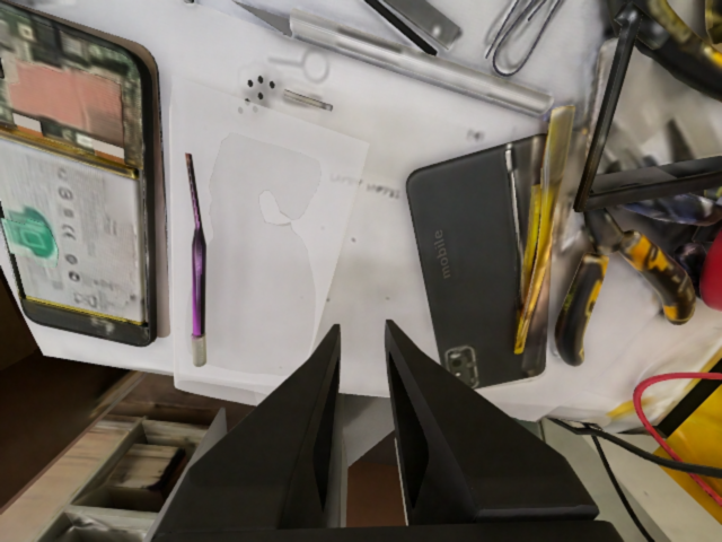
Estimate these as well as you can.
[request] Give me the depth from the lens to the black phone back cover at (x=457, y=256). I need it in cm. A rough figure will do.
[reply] ~14 centimeters
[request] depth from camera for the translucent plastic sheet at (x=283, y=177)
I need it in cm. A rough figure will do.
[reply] ~11 centimeters
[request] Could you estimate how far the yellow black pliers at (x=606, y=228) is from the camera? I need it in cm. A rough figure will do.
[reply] ~13 centimeters
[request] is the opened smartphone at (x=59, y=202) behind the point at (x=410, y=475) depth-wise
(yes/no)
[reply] Yes
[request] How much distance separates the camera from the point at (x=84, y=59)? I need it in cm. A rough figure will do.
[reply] ~10 centimeters
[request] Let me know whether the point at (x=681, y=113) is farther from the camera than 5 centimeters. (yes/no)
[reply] Yes
